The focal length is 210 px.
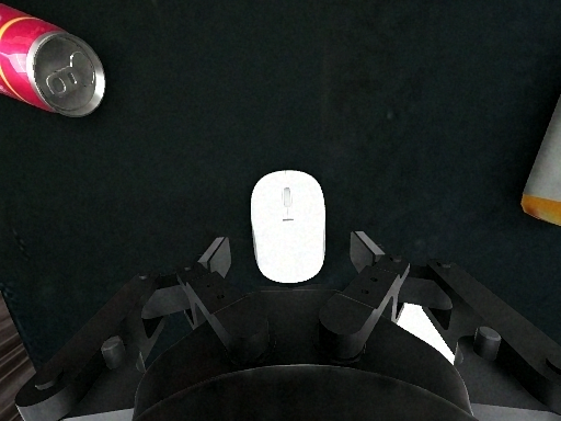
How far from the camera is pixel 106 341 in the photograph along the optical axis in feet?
0.212

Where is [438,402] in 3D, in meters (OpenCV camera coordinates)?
(0.020, 0.024, 0.027)

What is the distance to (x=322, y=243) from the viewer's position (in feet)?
0.542

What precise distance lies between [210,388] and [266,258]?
0.453 ft

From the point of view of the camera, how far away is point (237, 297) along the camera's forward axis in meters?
0.073

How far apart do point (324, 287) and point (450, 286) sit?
0.154 ft

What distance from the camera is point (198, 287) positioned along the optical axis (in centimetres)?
8.0

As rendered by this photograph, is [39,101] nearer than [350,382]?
No

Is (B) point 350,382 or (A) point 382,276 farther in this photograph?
(A) point 382,276

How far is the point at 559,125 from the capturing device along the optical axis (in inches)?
5.78

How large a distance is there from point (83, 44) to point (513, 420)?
256 millimetres

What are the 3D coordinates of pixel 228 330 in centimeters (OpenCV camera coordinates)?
(-1.4, 3.2, 5.6)

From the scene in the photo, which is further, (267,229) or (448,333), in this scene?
(267,229)

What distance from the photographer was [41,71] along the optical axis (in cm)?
12.3

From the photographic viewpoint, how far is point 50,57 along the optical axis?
0.125m

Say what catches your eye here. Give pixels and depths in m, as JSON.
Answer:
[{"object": "red drink can", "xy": [25, 56], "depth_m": 0.115}, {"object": "white computer mouse", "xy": [301, 202], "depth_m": 0.158}]

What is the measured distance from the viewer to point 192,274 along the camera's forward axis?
0.324 ft

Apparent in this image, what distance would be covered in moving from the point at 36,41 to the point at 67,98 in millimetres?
33
